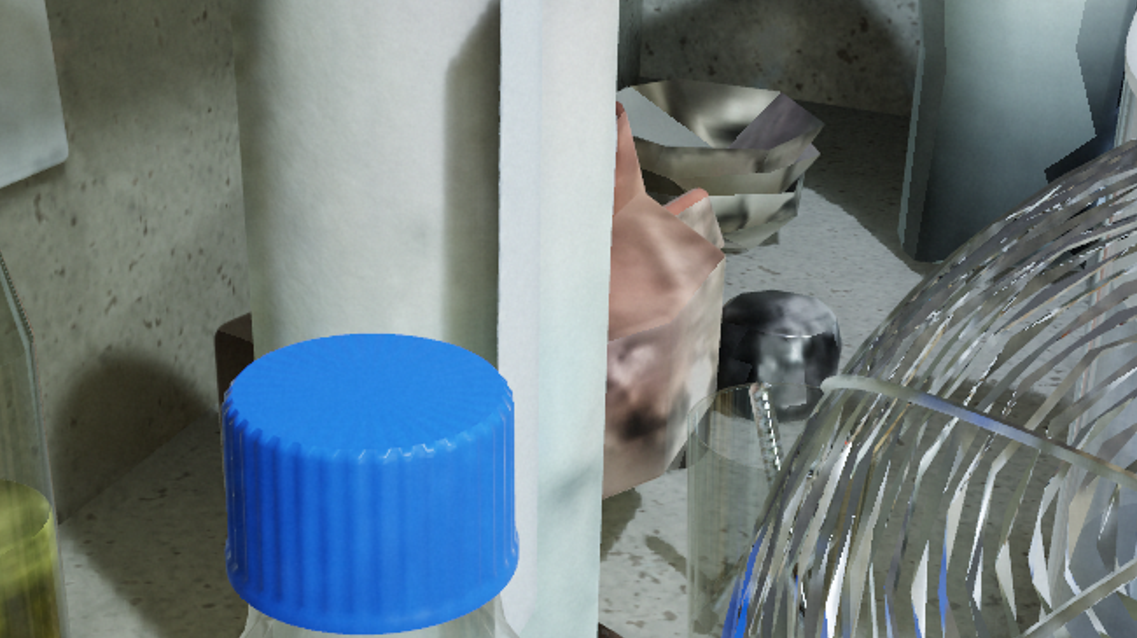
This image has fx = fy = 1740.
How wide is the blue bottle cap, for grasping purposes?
Probably around 36 mm.

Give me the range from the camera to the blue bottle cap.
The camera is 213 mm from the blue bottle cap.

